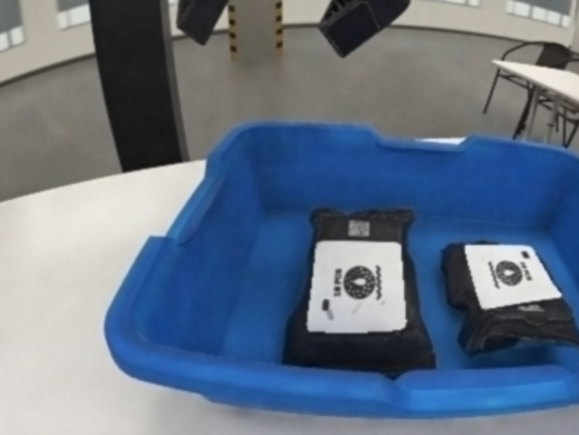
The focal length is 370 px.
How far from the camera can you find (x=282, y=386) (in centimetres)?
11.3

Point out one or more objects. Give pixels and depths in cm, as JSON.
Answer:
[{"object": "black packet", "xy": [381, 299], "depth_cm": 19.7}]

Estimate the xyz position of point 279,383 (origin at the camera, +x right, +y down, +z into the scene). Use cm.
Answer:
(-0.5, 5.5, 11.4)

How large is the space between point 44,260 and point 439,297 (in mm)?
345

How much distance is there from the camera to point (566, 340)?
0.158 meters

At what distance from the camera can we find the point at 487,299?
20.4 cm

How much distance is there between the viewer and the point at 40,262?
297 mm

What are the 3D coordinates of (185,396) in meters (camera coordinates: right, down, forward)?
(-0.063, 0.101, 0.192)

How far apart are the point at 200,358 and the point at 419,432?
0.124 m

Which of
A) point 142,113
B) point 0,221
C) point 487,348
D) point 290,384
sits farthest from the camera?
point 142,113

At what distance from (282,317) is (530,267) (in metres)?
0.174

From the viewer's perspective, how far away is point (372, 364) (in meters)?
0.189

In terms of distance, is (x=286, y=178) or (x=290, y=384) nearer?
(x=290, y=384)

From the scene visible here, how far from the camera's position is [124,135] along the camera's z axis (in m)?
0.747

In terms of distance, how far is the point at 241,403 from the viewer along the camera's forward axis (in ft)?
0.554

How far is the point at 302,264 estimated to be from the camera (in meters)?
0.274

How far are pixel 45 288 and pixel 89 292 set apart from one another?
0.167ft

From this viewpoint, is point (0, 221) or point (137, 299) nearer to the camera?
point (137, 299)
